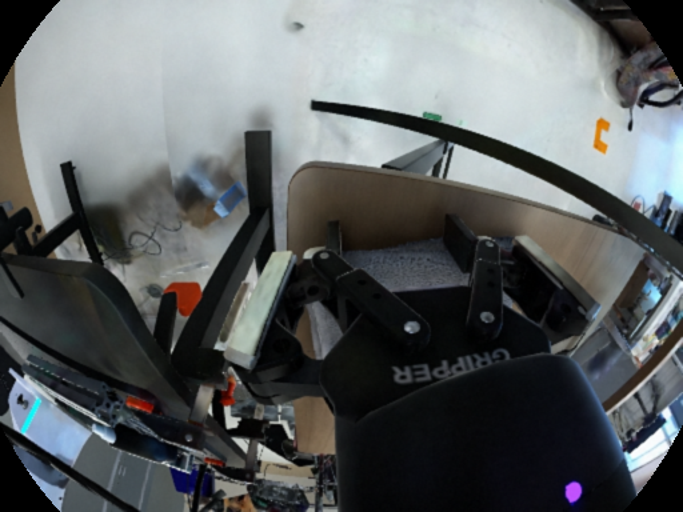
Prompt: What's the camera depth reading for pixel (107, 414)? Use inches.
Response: about 6.5 inches

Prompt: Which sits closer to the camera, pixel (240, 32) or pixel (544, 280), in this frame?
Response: pixel (544, 280)

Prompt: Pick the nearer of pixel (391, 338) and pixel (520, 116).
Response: pixel (391, 338)

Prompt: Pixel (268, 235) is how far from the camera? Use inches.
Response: about 35.1 inches

